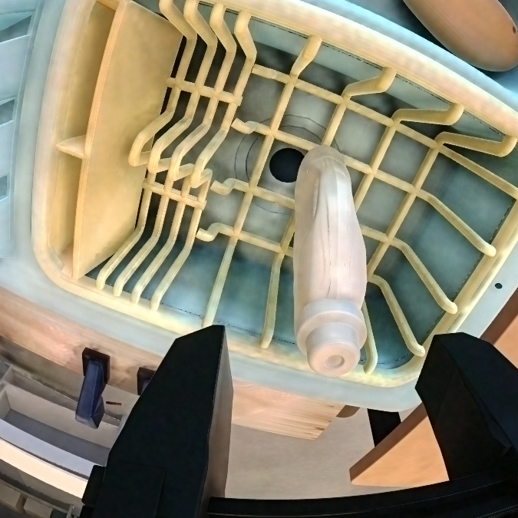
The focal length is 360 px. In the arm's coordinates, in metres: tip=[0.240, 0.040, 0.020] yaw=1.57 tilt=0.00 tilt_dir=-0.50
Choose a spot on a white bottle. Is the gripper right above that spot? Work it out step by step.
White bottle: at (321, 272)
Spot straight below the gripper: (331, 357)
Error right in the picture ~ -0.001 m
Error up in the picture ~ 0.015 m
Picture right, in the arm's axes = (cos(yaw), sin(yaw)) = (cos(1.57), sin(1.57)) = (0.001, 1.000)
Picture up, in the arm's axes = (-sin(yaw), cos(yaw)) = (-1.000, 0.001)
Move = error right * picture right + error up * picture up = -0.001 * (0.001, 1.000) + 0.015 * (-1.000, 0.001) = (-0.015, -0.001) m
Target = tip + move = (0.240, 0.040) + (-0.015, -0.001) = (0.225, 0.039) m
Length of the move = sqrt((-0.015)**2 + (-0.001)**2) = 0.015 m
Lined up (within 0.02 m)? 0.015 < 0.02, so yes
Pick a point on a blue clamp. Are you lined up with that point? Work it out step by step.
Blue clamp: at (98, 381)
Spot straight below the gripper: (331, 357)
Error right in the picture ~ -0.164 m
Error up in the picture ~ -0.158 m
Picture right, in the arm's axes = (cos(yaw), sin(yaw)) = (cos(1.57), sin(1.57)) = (0.001, 1.000)
Picture up, in the arm's axes = (-sin(yaw), cos(yaw)) = (-1.000, 0.001)
Move = error right * picture right + error up * picture up = -0.164 * (0.001, 1.000) + (-0.158) * (-1.000, 0.001) = (0.158, -0.164) m
Target = tip + move = (0.240, 0.040) + (0.158, -0.164) = (0.398, -0.124) m
Length of the move = sqrt(0.158**2 + (-0.164)**2) = 0.228 m
Lined up (within 0.02 m)? 0.228 >= 0.02, so no
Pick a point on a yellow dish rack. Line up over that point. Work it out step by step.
Yellow dish rack: at (107, 81)
Spot straight below the gripper: (331, 357)
Error right in the picture ~ -0.069 m
Error up in the picture ~ 0.067 m
Picture right, in the arm's axes = (cos(yaw), sin(yaw)) = (cos(1.57), sin(1.57)) = (0.001, 1.000)
Picture up, in the arm's axes = (-sin(yaw), cos(yaw)) = (-1.000, 0.001)
Move = error right * picture right + error up * picture up = -0.069 * (0.001, 1.000) + 0.067 * (-1.000, 0.001) = (-0.067, -0.069) m
Target = tip + move = (0.240, 0.040) + (-0.067, -0.069) = (0.173, -0.029) m
Length of the move = sqrt((-0.067)**2 + (-0.069)**2) = 0.096 m
Already lined up (within 0.02 m)? 0.096 >= 0.02, so no
